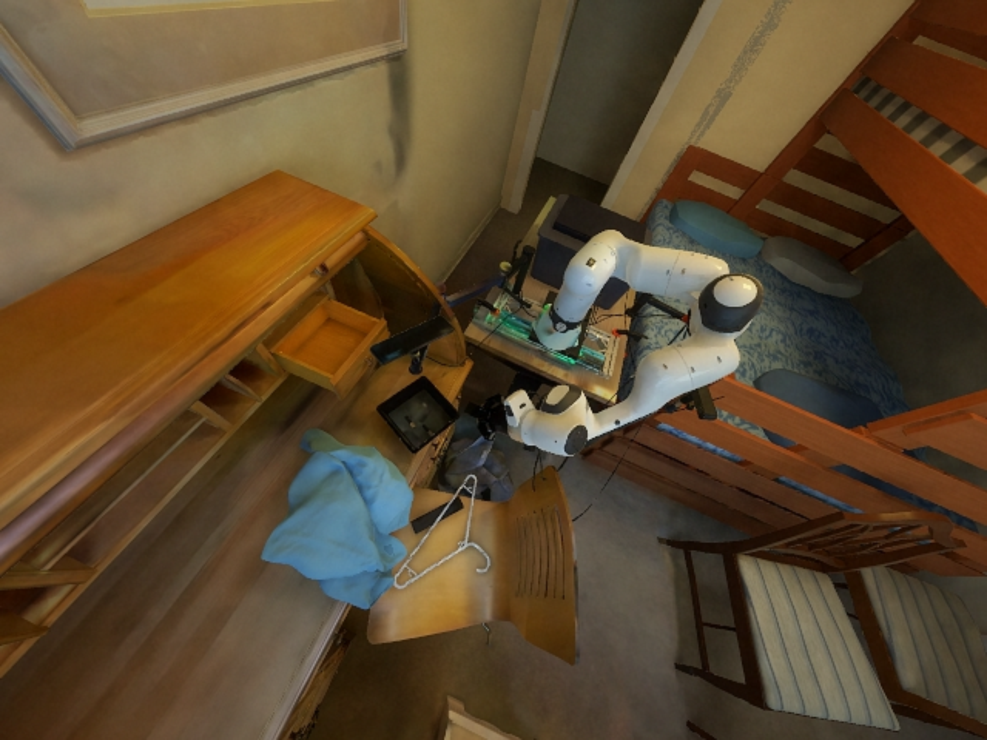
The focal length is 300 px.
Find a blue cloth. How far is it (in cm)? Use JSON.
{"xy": [353, 494], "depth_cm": 64.5}
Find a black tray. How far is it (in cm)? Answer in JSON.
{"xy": [415, 398], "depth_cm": 90.4}
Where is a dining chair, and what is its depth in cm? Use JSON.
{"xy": [790, 632], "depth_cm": 105.7}
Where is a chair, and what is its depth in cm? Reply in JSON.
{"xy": [457, 600], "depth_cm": 95.0}
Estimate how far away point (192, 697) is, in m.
0.529
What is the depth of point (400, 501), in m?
0.675
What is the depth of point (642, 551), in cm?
154.8
